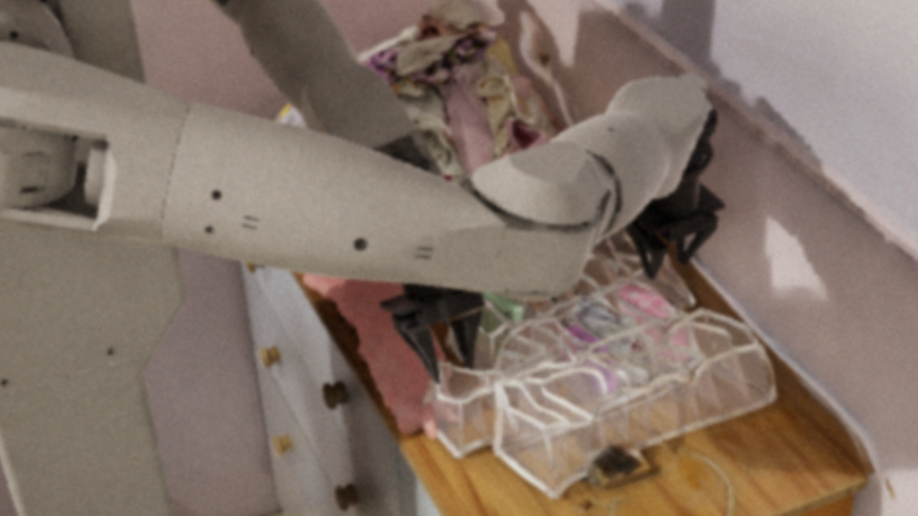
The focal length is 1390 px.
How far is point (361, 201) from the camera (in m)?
1.060
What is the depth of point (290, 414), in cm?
231.6
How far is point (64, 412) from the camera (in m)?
1.401
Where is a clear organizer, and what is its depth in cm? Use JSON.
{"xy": [629, 398], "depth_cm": 157.2}
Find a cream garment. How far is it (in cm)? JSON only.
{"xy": [499, 101], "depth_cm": 193.8}
